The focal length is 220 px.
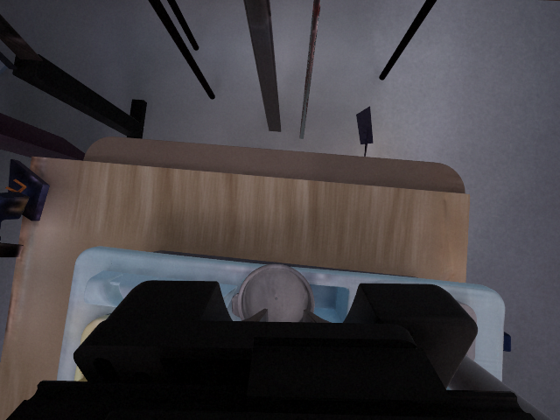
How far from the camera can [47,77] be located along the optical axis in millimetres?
621

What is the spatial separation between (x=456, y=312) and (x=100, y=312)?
26.8 cm

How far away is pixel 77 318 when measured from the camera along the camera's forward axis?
0.661ft

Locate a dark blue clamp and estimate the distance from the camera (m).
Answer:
(18, 199), 0.266 m

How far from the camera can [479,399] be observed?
3.5 cm

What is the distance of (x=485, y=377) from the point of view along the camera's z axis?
9.9 centimetres

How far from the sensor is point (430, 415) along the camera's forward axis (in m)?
0.031

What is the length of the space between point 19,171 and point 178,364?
16.72 inches

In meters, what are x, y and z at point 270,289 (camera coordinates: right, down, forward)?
(-0.008, 0.071, 0.194)

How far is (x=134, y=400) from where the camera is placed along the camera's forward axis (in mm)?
36

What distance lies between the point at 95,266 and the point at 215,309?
224 millimetres

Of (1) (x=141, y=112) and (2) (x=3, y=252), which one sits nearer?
(2) (x=3, y=252)

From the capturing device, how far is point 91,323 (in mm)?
193

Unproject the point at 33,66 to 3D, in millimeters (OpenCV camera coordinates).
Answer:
(-679, -394, 594)

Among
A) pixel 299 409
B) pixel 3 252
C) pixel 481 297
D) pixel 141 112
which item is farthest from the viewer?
pixel 141 112

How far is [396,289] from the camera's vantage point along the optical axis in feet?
0.158

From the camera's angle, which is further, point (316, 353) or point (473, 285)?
point (473, 285)

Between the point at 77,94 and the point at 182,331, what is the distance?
101.4cm
